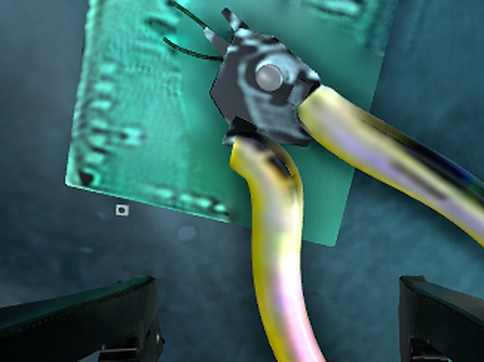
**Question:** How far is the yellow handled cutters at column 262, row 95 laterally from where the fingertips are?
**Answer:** left by 0.2 inches

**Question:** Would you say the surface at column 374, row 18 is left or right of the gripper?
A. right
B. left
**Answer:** A. right

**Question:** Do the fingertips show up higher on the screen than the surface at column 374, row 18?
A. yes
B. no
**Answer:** B. no

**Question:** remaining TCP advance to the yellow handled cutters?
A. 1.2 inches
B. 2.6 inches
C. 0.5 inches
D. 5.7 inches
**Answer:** A. 1.2 inches

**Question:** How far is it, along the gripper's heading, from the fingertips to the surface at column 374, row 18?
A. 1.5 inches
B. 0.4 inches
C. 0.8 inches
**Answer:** A. 1.5 inches

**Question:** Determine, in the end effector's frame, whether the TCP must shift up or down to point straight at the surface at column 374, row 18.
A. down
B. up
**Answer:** B. up

